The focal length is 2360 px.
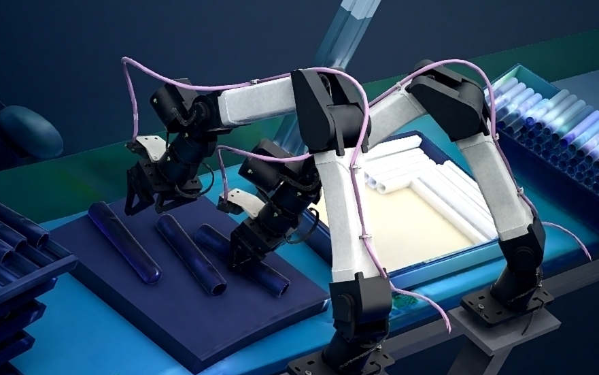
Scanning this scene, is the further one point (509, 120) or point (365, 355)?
point (509, 120)

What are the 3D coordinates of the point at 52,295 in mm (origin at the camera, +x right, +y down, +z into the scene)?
(-391, 171, 3747)

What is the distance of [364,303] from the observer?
3.471 metres

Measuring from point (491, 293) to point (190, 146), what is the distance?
572 mm

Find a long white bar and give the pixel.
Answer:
(402, 162)

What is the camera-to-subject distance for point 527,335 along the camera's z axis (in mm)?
3898

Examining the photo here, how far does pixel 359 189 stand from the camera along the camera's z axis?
3498 mm

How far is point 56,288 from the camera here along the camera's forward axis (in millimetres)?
3766

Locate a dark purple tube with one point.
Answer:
[143,261]

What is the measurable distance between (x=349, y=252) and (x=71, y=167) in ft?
2.849

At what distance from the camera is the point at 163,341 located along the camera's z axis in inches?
147.45

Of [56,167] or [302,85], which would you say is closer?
[302,85]

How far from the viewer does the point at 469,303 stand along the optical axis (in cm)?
384.1

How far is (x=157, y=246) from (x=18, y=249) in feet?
1.782

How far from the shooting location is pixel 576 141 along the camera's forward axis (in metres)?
4.760

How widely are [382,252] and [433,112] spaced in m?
0.553

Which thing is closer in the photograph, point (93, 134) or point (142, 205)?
point (142, 205)

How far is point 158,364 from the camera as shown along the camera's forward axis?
3.715 m

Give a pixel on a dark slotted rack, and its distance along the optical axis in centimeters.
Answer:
[54,256], 343.1 centimeters

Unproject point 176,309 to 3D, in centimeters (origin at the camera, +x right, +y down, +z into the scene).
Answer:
(-19.8, 19.6, 379.8)
